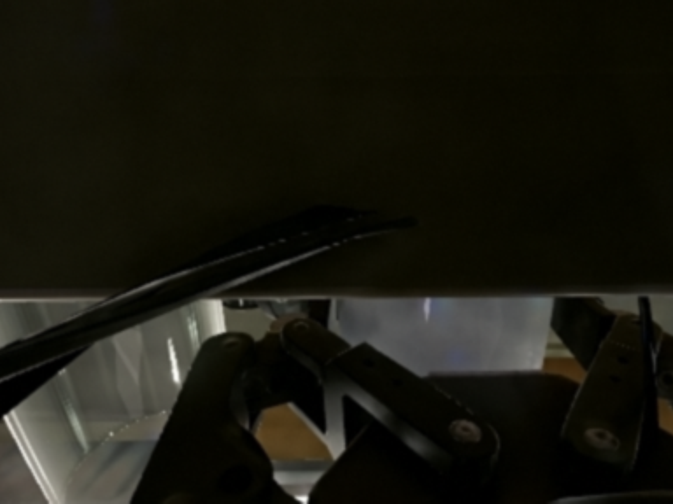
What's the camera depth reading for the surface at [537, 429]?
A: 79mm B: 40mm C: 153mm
A
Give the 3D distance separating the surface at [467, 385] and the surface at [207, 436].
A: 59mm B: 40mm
A
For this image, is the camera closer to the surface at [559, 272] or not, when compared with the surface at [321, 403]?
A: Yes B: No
A
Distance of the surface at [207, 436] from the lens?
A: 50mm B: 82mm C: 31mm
B
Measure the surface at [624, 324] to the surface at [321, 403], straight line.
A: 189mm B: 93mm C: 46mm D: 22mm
B
